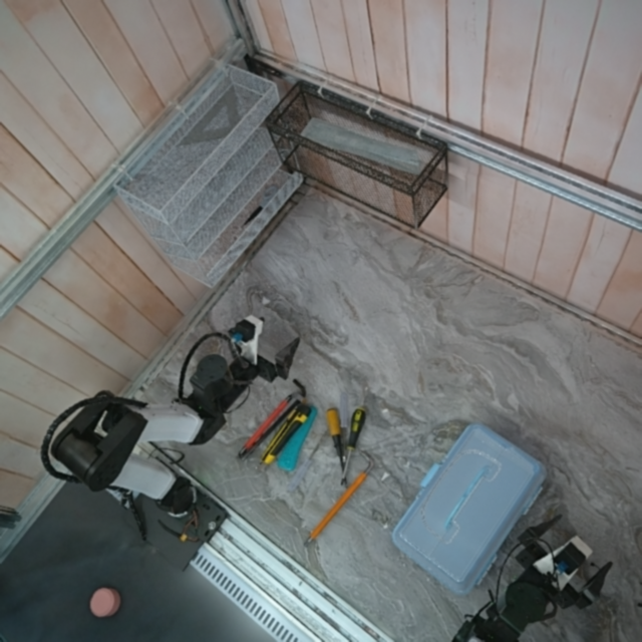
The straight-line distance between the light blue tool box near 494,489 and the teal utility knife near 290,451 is 16.3 inches.
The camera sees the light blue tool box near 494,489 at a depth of 40.7 inches.
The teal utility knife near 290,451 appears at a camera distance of 49.1 inches.
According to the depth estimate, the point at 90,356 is 52.0 inches from the camera.
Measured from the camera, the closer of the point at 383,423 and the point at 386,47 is the point at 386,47.
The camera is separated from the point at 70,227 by 41.6 inches.
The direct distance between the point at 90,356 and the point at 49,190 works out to 16.1 inches.
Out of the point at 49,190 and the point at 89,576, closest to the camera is the point at 49,190.
